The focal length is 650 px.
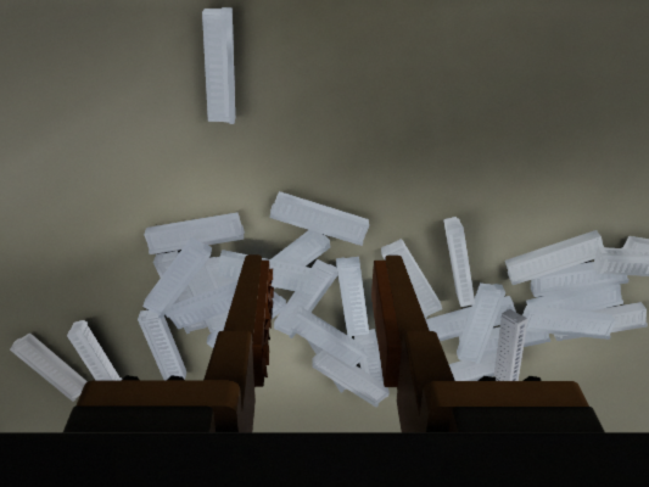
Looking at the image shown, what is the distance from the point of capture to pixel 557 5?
176 mm

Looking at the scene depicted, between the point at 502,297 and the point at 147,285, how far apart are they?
119 millimetres

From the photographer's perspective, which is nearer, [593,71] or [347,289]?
[593,71]

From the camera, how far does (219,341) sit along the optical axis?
0.437ft

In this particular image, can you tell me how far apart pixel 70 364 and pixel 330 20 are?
15.5 centimetres

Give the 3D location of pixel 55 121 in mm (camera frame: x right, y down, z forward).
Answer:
(-79, -36, 188)

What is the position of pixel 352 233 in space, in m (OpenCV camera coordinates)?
(0.009, -0.003, 0.206)

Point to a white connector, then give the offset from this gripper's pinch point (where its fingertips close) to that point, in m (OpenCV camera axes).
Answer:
[631,241], offset (0.100, -0.010, 0.042)

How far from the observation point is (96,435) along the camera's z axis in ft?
0.317

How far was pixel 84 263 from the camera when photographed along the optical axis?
214 mm

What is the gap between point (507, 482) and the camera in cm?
9.1

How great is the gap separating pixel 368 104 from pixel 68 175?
0.094 meters

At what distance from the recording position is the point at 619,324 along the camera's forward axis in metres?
0.230

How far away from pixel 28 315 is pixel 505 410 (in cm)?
17.8

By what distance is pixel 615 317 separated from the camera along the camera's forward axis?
22.8cm

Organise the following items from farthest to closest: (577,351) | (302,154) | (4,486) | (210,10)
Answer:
1. (577,351)
2. (302,154)
3. (210,10)
4. (4,486)

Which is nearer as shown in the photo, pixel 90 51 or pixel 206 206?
pixel 90 51

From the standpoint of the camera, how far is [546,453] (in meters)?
0.095
